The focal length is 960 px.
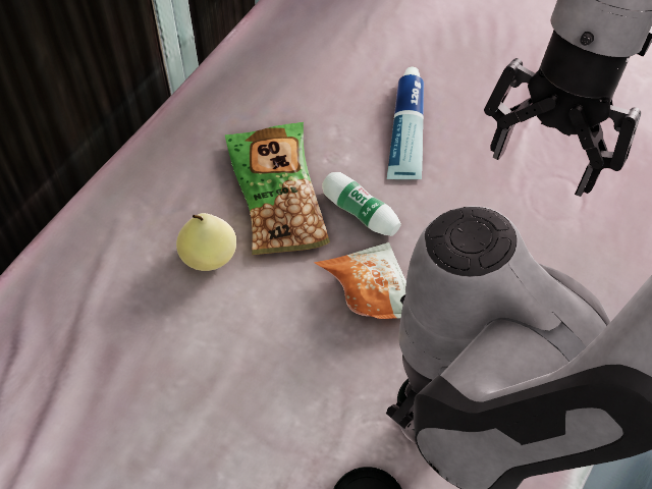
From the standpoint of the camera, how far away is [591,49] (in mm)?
859

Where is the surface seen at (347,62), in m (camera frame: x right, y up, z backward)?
(0.032, 0.265, -1.402)

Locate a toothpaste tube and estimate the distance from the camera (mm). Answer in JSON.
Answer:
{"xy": [413, 97], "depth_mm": 1330}

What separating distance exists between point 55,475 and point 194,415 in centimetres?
16.7

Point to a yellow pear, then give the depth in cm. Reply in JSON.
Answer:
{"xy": [199, 249], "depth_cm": 117.0}

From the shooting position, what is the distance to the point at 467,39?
1426 millimetres

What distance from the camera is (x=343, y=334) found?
1.172 meters

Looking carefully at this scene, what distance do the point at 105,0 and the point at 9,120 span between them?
0.764 ft

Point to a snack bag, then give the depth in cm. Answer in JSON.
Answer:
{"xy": [271, 202], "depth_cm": 124.4}

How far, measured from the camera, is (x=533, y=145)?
1.323 metres

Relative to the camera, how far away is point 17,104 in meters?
1.375

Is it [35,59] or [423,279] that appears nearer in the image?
[423,279]

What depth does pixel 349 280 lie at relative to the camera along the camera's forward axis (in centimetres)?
116.9

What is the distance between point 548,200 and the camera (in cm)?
127.6

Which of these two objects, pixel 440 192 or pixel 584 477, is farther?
pixel 440 192

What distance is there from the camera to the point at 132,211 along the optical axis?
4.153 feet

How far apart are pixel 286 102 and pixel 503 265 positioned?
0.707 m

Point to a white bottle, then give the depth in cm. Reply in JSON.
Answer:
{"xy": [347, 201], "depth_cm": 123.8}

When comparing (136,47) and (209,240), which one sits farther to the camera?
(136,47)

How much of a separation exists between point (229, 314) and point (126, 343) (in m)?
0.129

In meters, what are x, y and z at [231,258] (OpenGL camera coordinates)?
(-0.121, -0.018, -1.229)
